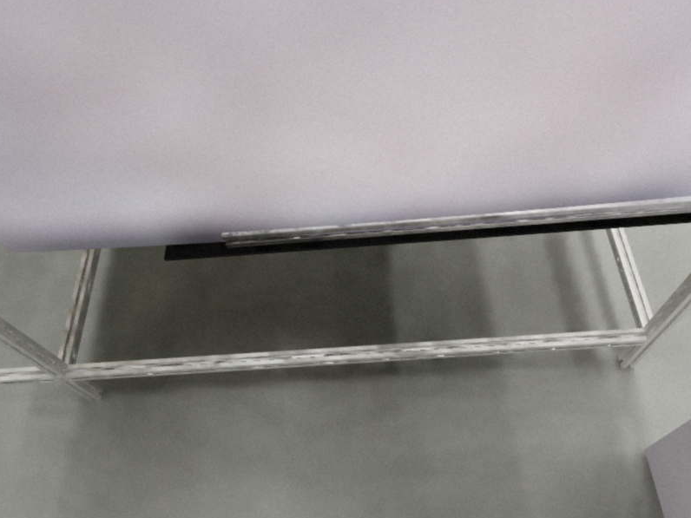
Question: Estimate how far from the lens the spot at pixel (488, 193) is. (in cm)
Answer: 73.0cm

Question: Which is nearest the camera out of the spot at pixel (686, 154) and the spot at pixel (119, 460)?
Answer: the spot at pixel (686, 154)

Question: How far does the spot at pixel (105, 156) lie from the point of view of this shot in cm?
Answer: 62.8cm

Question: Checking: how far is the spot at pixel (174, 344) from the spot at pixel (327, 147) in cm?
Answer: 103.7cm

